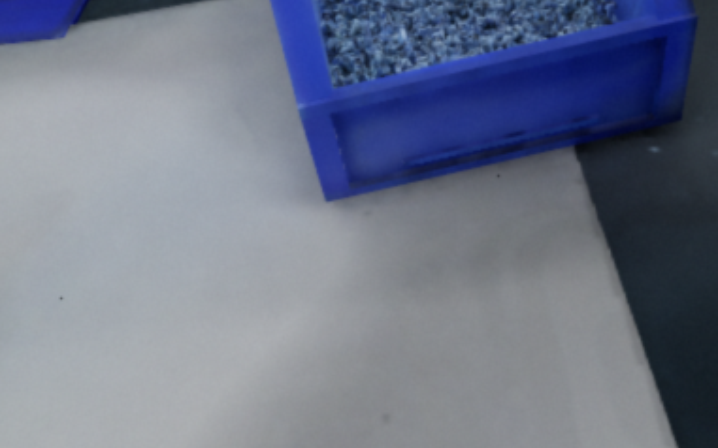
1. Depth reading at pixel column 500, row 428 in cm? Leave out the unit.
19.0
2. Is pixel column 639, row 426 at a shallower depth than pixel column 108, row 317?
Yes
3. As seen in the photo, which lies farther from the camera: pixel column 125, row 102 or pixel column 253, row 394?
pixel column 125, row 102
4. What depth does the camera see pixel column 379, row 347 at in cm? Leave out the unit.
21.1
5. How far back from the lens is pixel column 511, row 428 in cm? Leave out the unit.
19.0
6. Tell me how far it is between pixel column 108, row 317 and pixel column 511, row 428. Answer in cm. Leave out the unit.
11.9
